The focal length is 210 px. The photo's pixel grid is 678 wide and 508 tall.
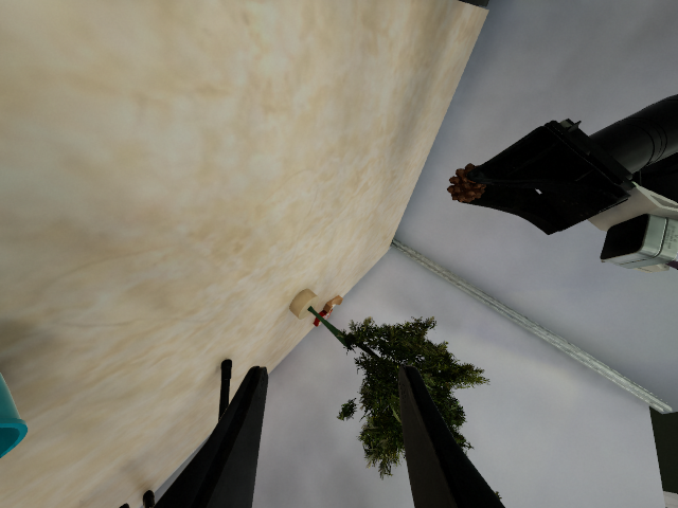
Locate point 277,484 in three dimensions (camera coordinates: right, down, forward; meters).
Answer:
(-0.137, 0.509, 0.455)

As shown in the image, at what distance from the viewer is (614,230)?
0.686 ft

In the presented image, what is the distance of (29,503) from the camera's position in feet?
0.691

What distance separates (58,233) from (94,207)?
0.074ft

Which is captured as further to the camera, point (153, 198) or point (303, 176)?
point (303, 176)

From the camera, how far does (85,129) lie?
0.109 m

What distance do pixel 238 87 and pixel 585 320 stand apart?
1.018 m

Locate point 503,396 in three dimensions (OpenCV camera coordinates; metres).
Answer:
(0.486, 0.421, 0.608)

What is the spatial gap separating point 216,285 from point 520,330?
38.56 inches

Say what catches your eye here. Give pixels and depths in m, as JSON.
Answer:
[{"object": "pinecone", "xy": [467, 191], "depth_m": 0.246}]

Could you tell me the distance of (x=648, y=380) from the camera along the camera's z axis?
60.8 centimetres

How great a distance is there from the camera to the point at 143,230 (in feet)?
0.507

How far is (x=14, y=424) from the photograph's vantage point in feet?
0.350

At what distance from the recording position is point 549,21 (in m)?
0.394

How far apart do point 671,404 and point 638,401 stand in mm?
62

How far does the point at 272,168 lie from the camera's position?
213 mm

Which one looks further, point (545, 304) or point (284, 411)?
point (545, 304)

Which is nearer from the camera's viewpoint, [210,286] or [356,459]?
[210,286]
